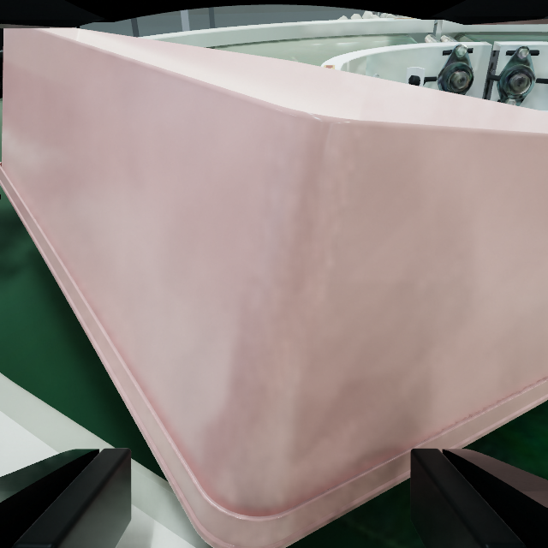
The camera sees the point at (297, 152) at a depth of 8.3cm.
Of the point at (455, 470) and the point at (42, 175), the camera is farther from the point at (42, 175).
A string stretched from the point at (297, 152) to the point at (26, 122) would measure 21.3cm.
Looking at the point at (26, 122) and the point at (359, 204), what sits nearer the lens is the point at (359, 204).
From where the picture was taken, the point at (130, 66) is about 13.4cm away.
